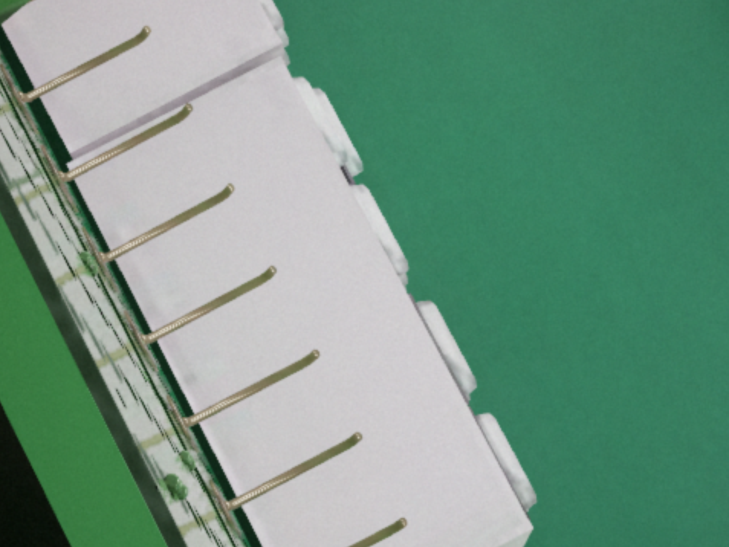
Give me the range from the camera to the spot at pixel <349, 378>. A rough figure will do. Say it as you would aloud. -> five feet
Given the spot at pixel <471, 349> and the spot at pixel <356, 479>, return the one farther from the camera. -> the spot at pixel <471, 349>
How far is the spot at pixel <174, 92> to the spot at pixel <471, 349>? A rough figure will do. Say it as you would aloud. -> one foot
Need to know if the spot at pixel <664, 113> is further from the camera than the spot at pixel <413, 381>. -> yes
Depth reading at the spot at pixel <404, 393>? A rough figure will do. Say it as you would aloud. -> five feet
I want to know how far the spot at pixel <174, 92> is from the camera. A rough figure will do. Say it as you would aloud. -> five feet
